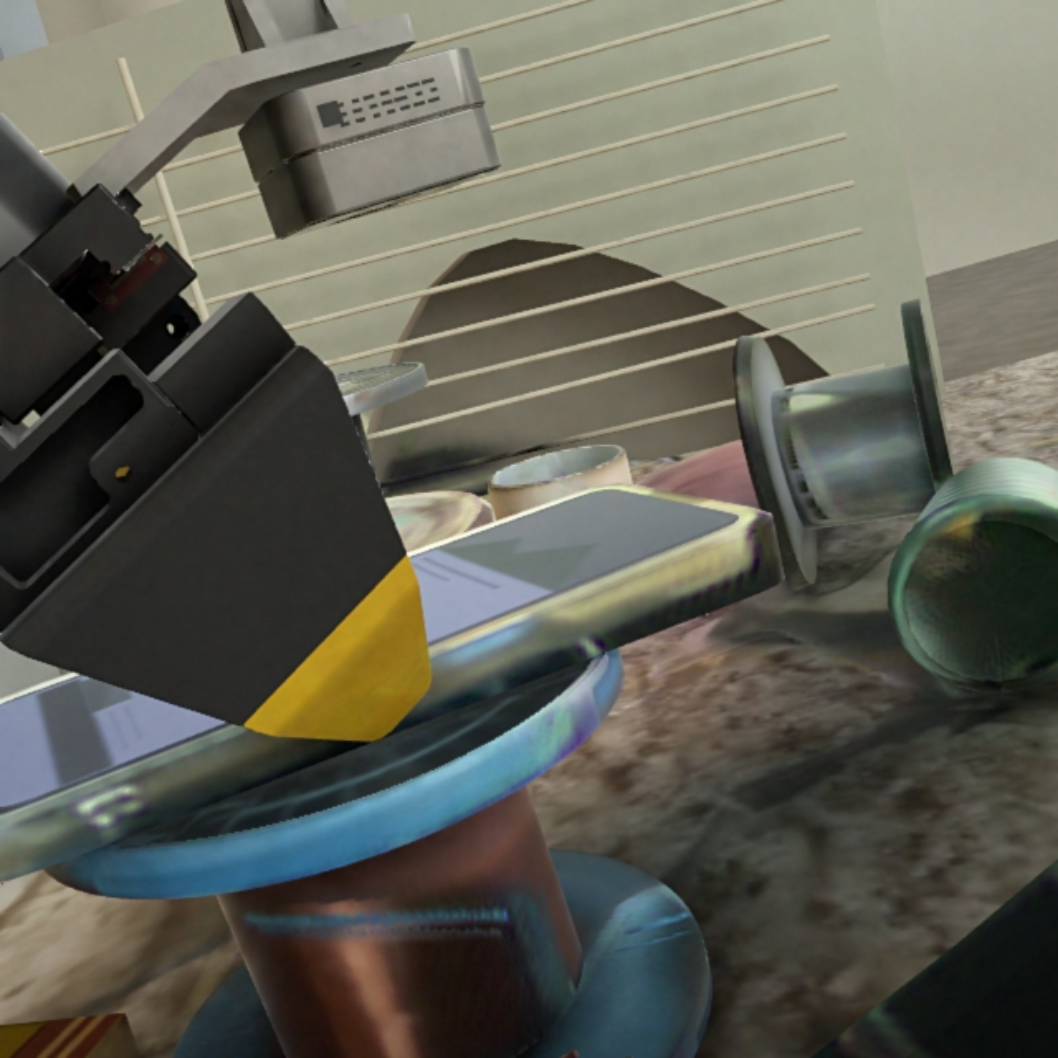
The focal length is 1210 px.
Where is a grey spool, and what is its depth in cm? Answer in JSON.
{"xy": [814, 452], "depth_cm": 47.6}
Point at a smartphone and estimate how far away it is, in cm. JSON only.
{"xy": [617, 587], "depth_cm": 24.0}
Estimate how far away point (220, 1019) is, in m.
0.30
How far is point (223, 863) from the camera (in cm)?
20.2
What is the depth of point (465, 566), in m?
0.28
